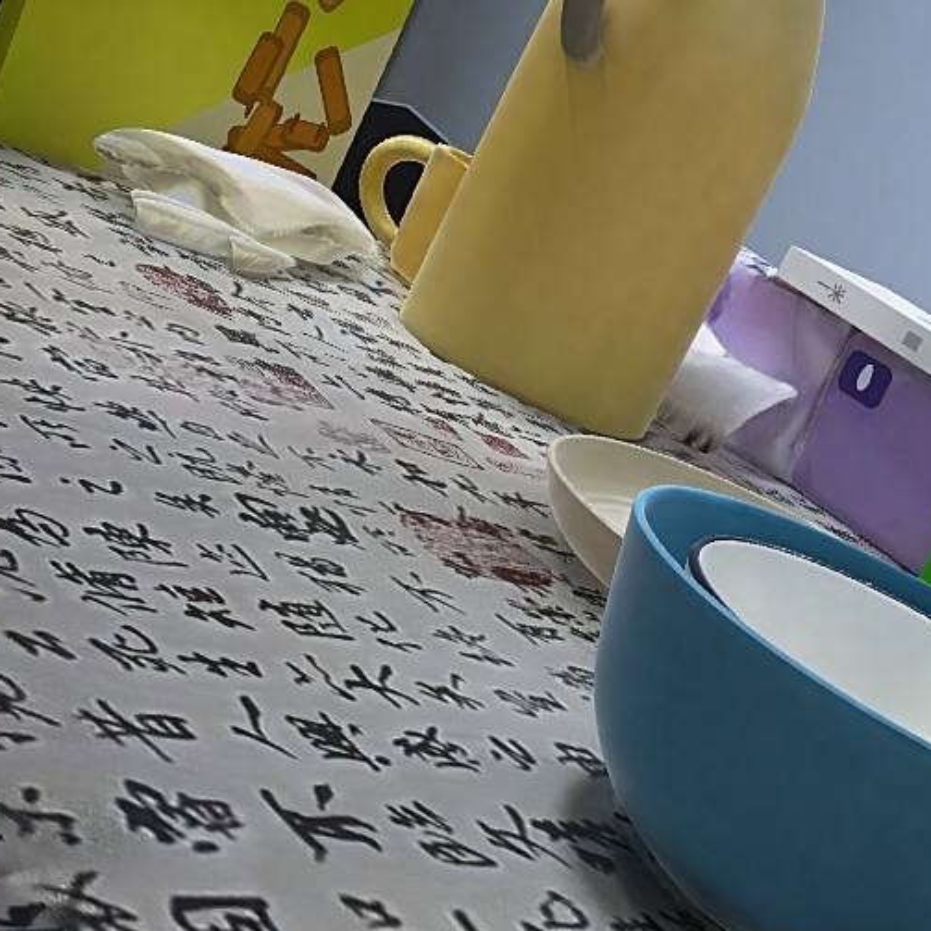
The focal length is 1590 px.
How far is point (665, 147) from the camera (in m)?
0.728
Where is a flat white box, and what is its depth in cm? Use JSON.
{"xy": [876, 304], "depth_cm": 84.6}
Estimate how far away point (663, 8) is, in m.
0.717
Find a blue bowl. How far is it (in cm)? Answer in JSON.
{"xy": [835, 896], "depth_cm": 31.3}
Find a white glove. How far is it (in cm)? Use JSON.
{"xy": [197, 200], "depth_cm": 75.1}
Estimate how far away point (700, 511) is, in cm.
40.6
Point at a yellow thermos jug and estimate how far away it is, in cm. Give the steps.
Position in the image: (626, 167)
Endpoints: (494, 111), (745, 237)
Apparent span = sqrt((745 - 494)^2 + (237 - 111)^2) = 281 px
Actual span ≈ 13.5 cm
Depth = focal length * actual span / apparent span = 1590 * 13.5 / 281 = 76.4 cm
